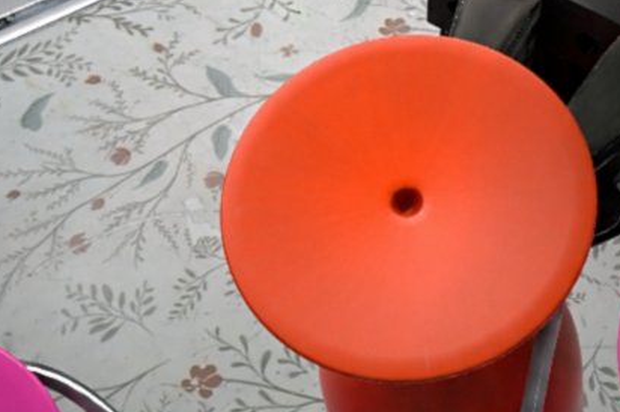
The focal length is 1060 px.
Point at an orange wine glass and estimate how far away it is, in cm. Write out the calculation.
Position in the image: (440, 196)
Edge pixels: (221, 201), (550, 318)
Apparent span = √((550 - 221)² + (318 - 201)²) = 349 px
Actual span ≈ 7.0 cm
Distance = focal length · actual span / apparent span = 1060 · 7.0 / 349 = 21.3 cm
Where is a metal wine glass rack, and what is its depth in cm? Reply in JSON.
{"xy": [75, 394], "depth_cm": 21.7}
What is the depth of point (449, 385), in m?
0.264
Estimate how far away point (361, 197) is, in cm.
21.6
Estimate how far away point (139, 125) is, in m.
0.621
